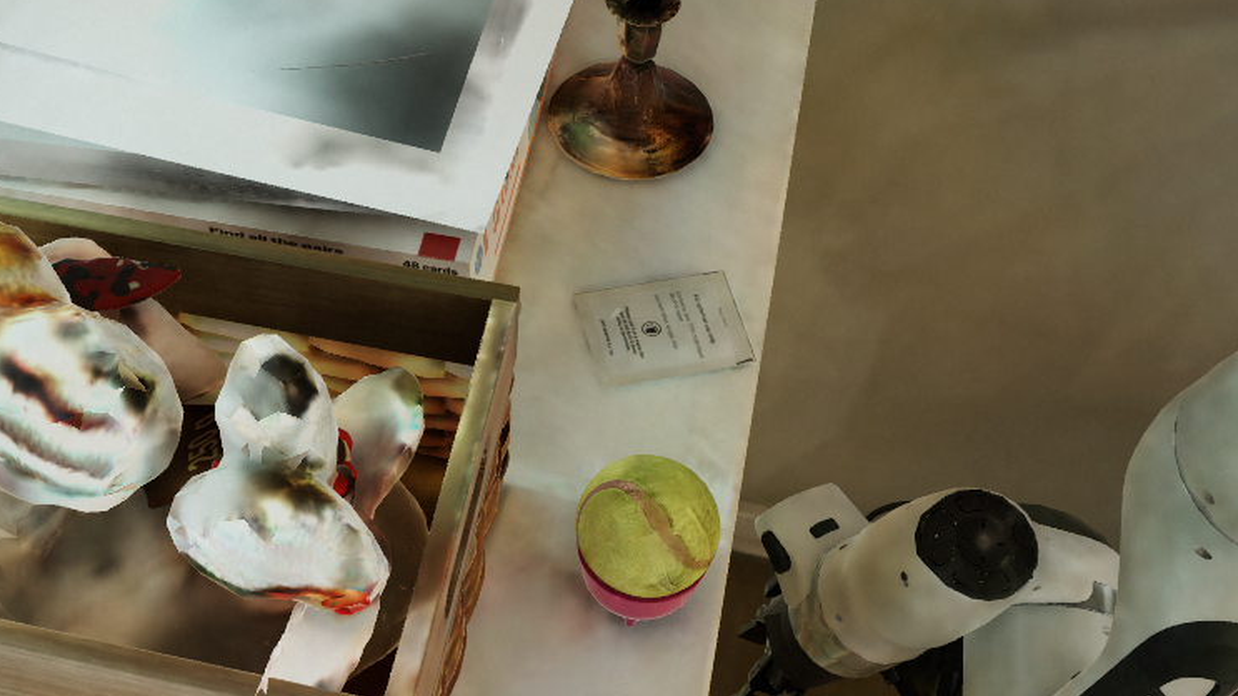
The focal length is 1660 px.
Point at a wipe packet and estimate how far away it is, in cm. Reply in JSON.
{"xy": [653, 317], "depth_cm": 86.6}
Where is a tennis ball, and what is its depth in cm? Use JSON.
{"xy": [647, 510], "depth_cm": 70.6}
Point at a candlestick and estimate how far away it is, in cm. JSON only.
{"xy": [667, 127], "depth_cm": 93.3}
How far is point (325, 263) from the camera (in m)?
0.654
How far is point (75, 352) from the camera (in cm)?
53.8
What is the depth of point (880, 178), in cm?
151.1
